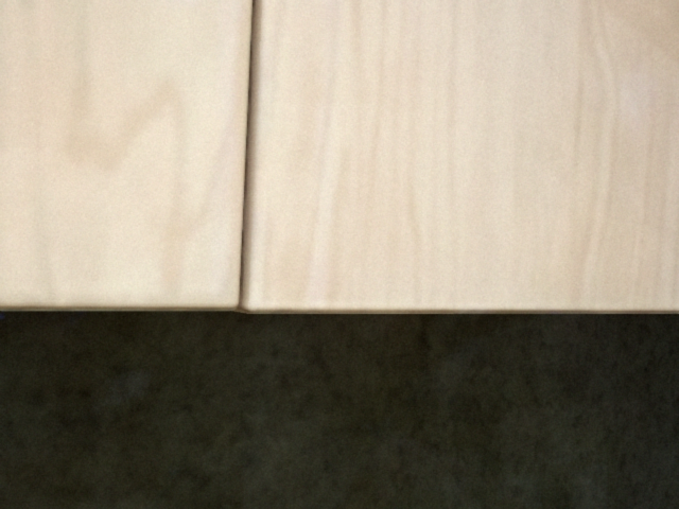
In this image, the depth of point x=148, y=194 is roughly 6 in.
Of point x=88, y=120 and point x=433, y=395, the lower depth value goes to point x=88, y=120.
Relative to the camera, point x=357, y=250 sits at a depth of 7 in.
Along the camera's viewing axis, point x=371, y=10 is 7 in out.
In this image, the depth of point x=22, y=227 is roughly 6 in.
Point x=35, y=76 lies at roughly 6 in from the camera.
